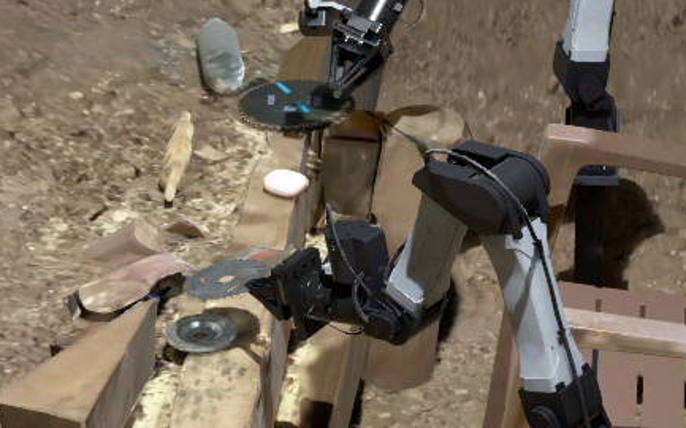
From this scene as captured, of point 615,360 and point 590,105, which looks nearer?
point 615,360

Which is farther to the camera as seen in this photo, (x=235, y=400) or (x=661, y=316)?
(x=661, y=316)

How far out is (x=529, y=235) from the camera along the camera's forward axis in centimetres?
280.2

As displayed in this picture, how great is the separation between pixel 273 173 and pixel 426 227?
71.9 centimetres

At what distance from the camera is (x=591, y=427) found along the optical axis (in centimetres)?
290.4

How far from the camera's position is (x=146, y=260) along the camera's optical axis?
335.7 centimetres

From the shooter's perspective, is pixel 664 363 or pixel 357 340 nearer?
pixel 664 363

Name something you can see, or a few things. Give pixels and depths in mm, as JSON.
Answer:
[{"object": "pale pink rounded block", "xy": [287, 183], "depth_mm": 3544}, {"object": "circular saw blade", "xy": [247, 273], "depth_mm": 3186}]

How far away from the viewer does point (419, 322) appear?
2.960 metres

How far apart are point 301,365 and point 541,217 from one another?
2.460 ft

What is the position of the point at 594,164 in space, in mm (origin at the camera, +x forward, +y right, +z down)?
(3430, 341, -68)

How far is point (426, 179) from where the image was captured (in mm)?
2817

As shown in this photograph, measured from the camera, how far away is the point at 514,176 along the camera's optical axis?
278.9cm

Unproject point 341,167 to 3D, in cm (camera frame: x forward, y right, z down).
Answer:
(375.2, -0.2, -7.0)

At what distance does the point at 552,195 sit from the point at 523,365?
0.650 metres

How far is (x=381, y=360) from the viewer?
395.7 centimetres

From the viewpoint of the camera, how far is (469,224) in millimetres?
2801

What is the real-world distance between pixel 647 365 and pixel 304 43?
3.138 feet
